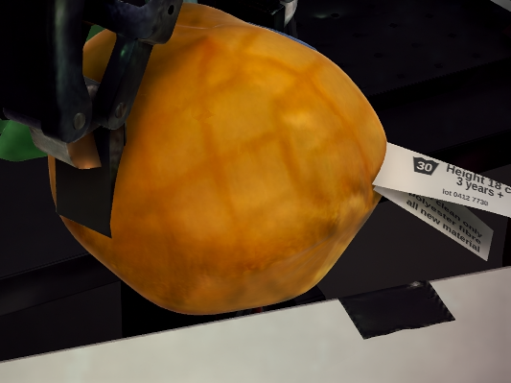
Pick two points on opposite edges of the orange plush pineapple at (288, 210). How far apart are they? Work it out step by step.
Real size ≈ 7.4 cm
Opposite edges: (232, 311), (357, 86)
Size in pixels = sqrt((357 - 232)^2 + (311 - 86)^2) = 257 px
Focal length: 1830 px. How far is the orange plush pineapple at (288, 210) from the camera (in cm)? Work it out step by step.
Depth = focal length * real size / size in pixels = 1830 * 7.4 / 257 = 52.7 cm
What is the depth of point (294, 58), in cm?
50.6
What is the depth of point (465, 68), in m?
1.059
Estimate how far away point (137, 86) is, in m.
0.491
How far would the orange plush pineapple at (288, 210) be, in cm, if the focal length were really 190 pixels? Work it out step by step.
Depth = focal length * real size / size in pixels = 190 * 7.4 / 257 = 5.5 cm
